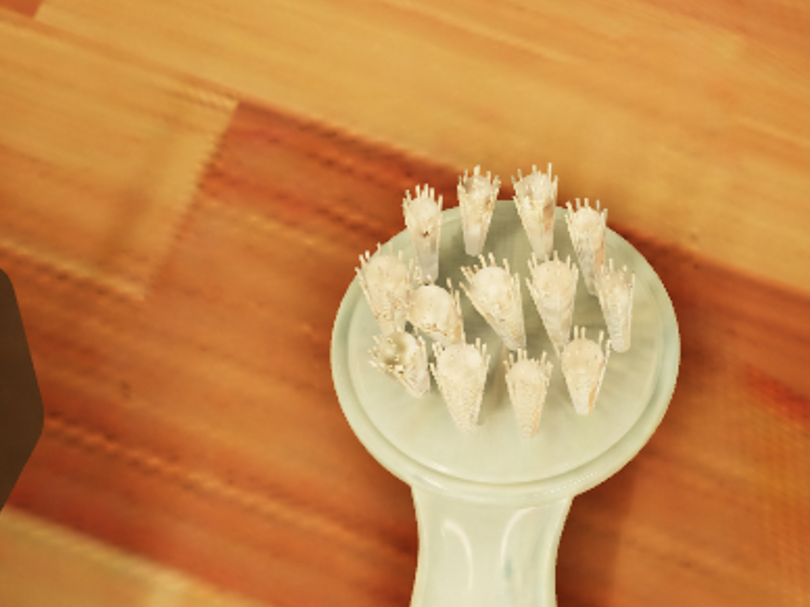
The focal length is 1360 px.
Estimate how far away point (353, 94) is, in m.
0.182
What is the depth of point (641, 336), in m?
0.160
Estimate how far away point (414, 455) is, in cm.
15.0
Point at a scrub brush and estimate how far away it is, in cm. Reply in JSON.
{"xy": [491, 384], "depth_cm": 15.5}
